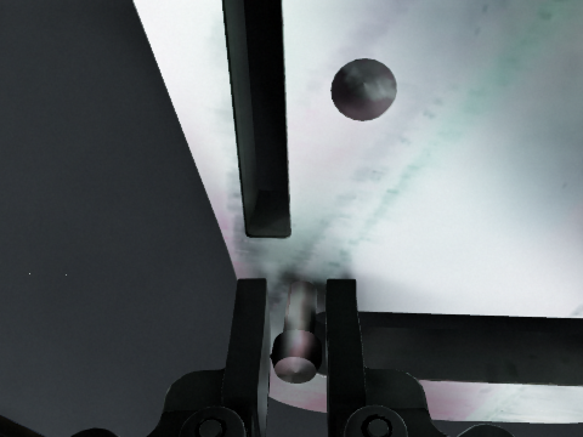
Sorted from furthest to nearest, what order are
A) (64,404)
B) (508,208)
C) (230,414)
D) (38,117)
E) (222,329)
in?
(64,404)
(222,329)
(38,117)
(508,208)
(230,414)

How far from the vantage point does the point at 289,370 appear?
120 millimetres

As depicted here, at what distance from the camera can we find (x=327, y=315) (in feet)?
0.396

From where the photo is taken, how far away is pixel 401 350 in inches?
6.61

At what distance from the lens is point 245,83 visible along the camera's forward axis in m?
0.124

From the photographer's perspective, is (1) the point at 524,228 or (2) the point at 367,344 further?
(2) the point at 367,344

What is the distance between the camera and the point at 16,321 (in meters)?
0.220

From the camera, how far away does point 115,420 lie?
0.261 metres

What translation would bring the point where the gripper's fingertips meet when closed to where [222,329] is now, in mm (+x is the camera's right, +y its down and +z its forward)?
(-28, 19, 70)

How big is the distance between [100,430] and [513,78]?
101 millimetres

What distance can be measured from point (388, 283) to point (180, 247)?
0.078 metres

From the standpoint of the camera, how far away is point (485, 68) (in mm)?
102

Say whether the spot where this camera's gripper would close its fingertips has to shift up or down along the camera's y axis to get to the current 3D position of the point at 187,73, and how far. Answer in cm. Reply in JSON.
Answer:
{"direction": "up", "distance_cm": 5.3}

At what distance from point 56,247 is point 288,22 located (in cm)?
13.0

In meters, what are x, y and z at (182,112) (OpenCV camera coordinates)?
(-0.023, -0.022, 0.113)

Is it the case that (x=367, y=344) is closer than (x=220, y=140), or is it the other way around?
(x=220, y=140)

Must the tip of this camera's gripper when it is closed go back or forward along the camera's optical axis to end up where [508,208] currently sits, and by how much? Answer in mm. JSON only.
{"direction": "back", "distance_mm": 19}

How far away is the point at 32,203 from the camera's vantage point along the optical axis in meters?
0.179

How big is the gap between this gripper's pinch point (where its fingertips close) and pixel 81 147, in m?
0.082

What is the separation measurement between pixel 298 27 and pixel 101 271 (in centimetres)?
13.0

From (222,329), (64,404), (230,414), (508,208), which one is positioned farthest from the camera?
(64,404)

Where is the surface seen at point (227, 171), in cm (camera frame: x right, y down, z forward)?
(-1.4, -1.1, 12.1)

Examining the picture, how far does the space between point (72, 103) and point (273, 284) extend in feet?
0.251

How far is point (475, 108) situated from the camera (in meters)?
0.107

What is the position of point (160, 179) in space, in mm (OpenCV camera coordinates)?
(-40, -12, 166)

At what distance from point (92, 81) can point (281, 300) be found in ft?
0.257
